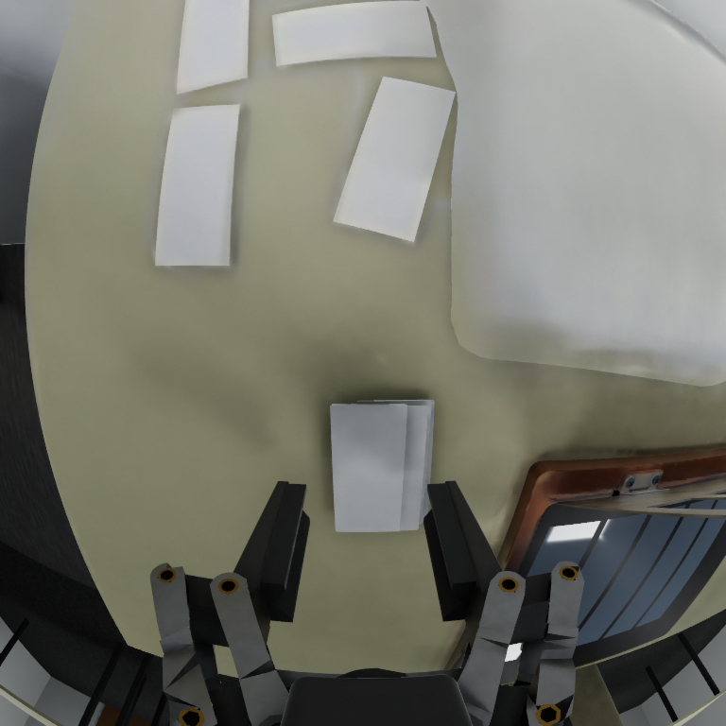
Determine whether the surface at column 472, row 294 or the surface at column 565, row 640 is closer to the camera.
The surface at column 565, row 640

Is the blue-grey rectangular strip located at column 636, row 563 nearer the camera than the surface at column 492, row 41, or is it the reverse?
The surface at column 492, row 41

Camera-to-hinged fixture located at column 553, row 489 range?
177 mm

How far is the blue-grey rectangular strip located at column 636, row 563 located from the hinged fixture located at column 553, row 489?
140 mm

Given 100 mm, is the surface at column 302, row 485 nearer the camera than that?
No

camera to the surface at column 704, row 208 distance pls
133 mm

